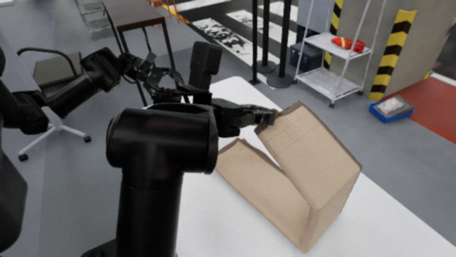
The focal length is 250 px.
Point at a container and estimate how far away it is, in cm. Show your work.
Location: (388, 111)
Opposite edges: (388, 99), (395, 120)
Apparent span = sqrt((395 - 388)^2 + (120 - 99)^2) = 22 px
True span ≈ 19.3 cm
Distance from the camera = focal length * true span / apparent span = 250 * 19.3 / 22 = 219.3 cm
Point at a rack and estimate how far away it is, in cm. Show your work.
Location: (338, 87)
Opposite edges: (302, 40), (371, 57)
Apparent span = sqrt((371 - 302)^2 + (57 - 40)^2) = 71 px
True span ≈ 61.8 cm
Distance from the camera = focal length * true span / apparent span = 250 * 61.8 / 71 = 217.6 cm
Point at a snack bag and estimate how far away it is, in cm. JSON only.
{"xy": [346, 44], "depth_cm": 214.7}
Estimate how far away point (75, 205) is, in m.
1.694
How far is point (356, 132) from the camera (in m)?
2.053
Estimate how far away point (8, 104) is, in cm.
63.3
